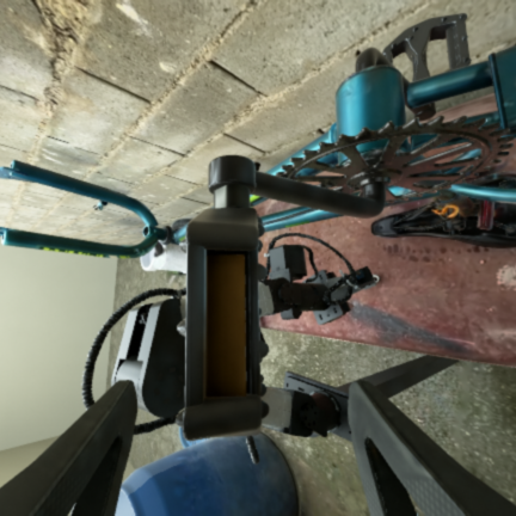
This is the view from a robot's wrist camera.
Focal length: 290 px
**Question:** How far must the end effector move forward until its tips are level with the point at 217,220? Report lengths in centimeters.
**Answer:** It's 3.3 centimeters.

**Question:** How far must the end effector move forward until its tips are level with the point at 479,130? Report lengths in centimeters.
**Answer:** It's 13.2 centimeters.

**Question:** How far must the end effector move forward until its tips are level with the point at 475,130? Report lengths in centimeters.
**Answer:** It's 13.1 centimeters.

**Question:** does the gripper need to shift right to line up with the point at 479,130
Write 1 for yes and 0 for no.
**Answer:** 1

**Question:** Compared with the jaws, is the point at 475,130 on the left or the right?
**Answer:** Looks like right.

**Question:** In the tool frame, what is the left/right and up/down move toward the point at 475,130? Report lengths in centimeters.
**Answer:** Shift 14.6 centimeters right and 7.1 centimeters up.

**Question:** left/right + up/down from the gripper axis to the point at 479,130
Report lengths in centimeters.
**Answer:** Move the gripper 14.8 centimeters right and 7.1 centimeters up.

